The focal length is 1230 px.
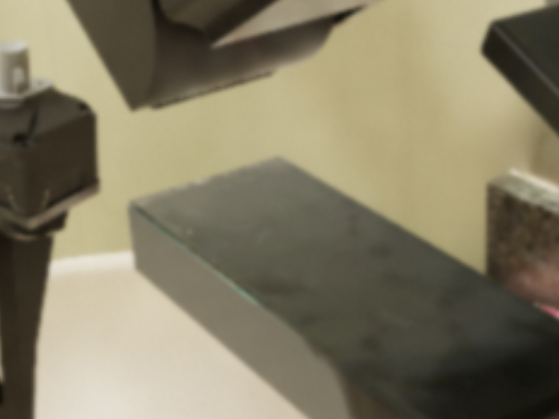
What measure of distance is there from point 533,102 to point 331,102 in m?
0.755

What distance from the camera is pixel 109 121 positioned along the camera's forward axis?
1.233 meters

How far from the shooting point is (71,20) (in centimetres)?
124.2

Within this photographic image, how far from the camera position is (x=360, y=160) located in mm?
864

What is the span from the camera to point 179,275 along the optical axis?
0.706 ft

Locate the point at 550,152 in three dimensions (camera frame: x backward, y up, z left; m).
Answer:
(-0.697, 0.032, -0.153)

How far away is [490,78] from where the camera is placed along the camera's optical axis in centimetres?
72.2

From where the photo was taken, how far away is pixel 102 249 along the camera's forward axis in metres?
1.358

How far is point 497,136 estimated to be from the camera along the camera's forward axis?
732 mm

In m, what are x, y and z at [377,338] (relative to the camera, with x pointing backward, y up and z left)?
(-0.179, -0.019, -0.014)

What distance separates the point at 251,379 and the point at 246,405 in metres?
0.011

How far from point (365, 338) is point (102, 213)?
3.818 feet

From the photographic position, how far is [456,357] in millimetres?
174

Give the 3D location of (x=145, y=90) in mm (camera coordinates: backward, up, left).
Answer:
(-474, 46, 52)

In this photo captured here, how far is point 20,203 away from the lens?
28.6cm
